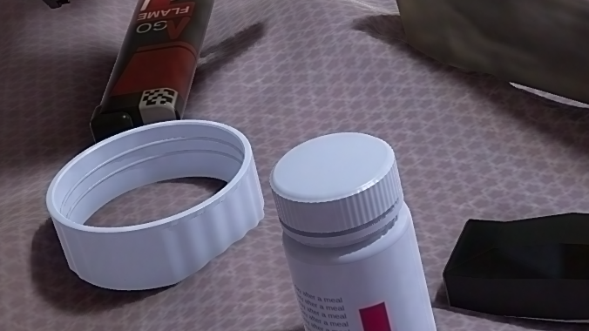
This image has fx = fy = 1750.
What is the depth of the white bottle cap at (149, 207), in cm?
40.8
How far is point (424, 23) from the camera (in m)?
0.486
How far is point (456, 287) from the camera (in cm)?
38.8
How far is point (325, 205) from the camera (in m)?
0.338
